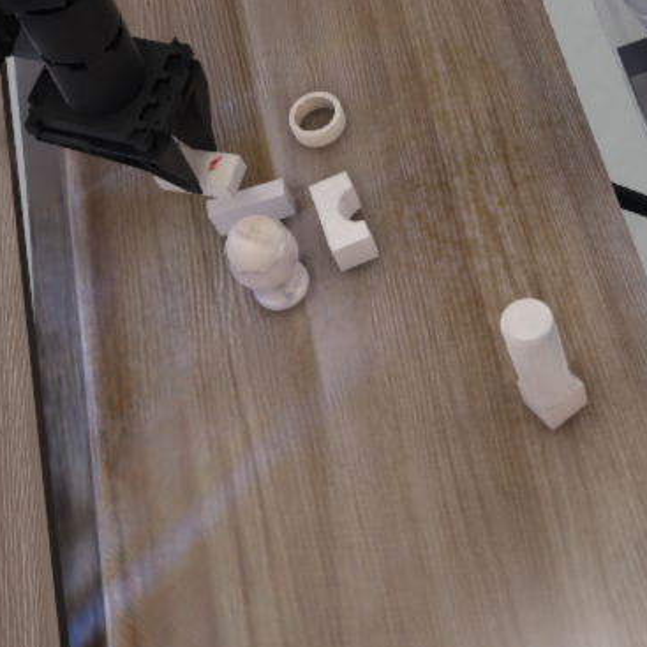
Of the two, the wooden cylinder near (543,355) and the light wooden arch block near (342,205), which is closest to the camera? wooden cylinder
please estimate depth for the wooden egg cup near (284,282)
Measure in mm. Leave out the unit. 947
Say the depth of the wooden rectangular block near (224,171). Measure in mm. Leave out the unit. 921
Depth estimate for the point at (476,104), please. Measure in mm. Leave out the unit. 990
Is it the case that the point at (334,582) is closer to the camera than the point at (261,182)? Yes.
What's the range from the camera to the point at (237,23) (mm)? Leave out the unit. 1099
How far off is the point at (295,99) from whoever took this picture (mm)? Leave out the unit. 1043
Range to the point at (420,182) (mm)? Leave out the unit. 972
